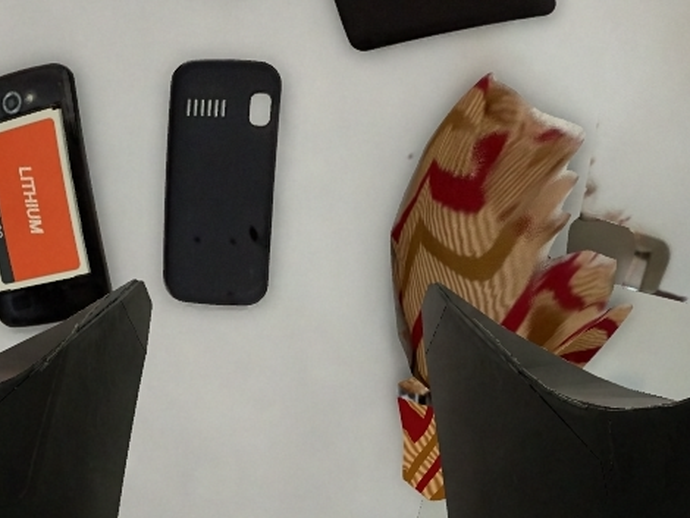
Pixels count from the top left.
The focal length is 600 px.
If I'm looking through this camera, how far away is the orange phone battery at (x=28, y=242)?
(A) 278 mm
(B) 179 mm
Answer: (A)
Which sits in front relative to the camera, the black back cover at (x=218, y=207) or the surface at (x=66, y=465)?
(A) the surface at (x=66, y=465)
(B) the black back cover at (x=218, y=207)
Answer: (A)
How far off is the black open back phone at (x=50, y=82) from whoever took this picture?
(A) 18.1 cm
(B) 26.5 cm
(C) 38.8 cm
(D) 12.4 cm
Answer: (B)
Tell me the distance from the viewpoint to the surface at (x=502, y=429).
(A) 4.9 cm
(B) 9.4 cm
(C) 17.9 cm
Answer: (B)
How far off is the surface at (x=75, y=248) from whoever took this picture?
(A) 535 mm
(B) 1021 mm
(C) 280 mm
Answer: (C)
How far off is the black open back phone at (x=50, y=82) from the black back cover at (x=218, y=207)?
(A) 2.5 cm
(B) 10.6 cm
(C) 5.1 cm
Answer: (B)
